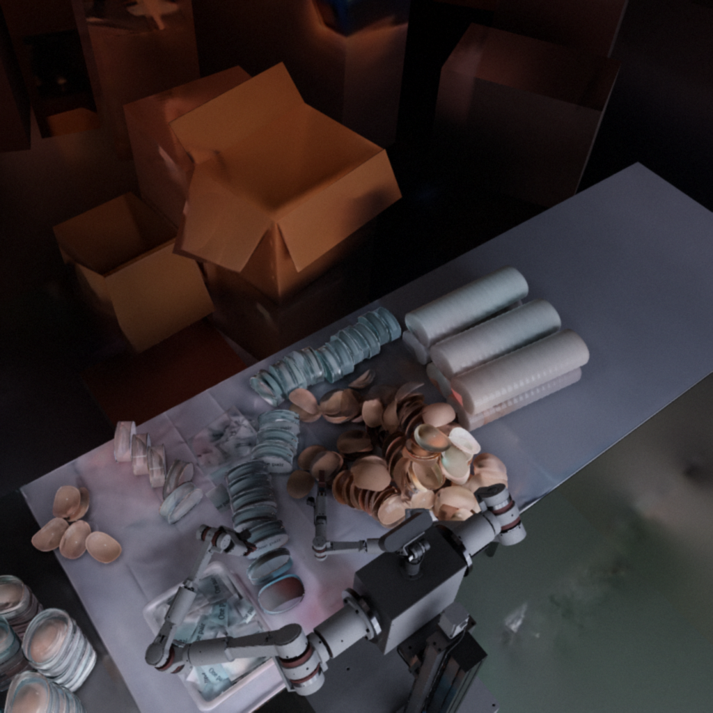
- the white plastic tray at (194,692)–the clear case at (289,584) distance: 0.49 meters
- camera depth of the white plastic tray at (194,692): 2.41 meters
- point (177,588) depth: 2.61 meters
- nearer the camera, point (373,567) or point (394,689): Point (373,567)
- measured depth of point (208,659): 2.13 meters
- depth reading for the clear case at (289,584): 2.75 meters
